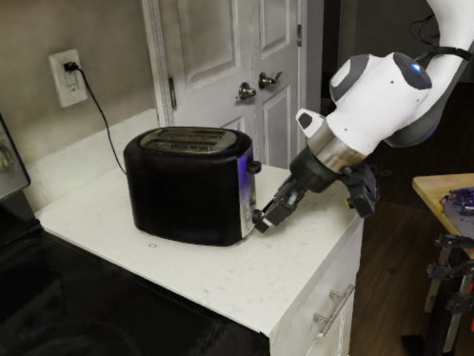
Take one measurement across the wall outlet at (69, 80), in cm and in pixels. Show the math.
True span ≈ 12.4 cm
Edges: (62, 51), (75, 102)
Span in pixels = √((75 − 62)² + (102 − 51)²) = 53 px
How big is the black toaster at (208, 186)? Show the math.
True span ≈ 24.1 cm
Edges: (128, 186), (255, 186)
Span in pixels = 255 − 128 = 127 px
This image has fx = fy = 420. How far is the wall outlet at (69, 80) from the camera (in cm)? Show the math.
Depth = focal length × true span / span in pixels = 420 × 12.4 / 53 = 98.3 cm
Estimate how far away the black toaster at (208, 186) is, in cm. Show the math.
Depth = focal length × true span / span in pixels = 420 × 24.1 / 127 = 79.7 cm
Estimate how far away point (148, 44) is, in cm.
120.0
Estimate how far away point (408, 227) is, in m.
2.27
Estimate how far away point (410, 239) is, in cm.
217.3
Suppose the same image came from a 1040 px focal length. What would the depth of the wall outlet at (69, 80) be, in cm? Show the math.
Depth = focal length × true span / span in pixels = 1040 × 12.4 / 53 = 243.3 cm
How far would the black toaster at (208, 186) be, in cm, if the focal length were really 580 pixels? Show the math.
Depth = focal length × true span / span in pixels = 580 × 24.1 / 127 = 110.1 cm
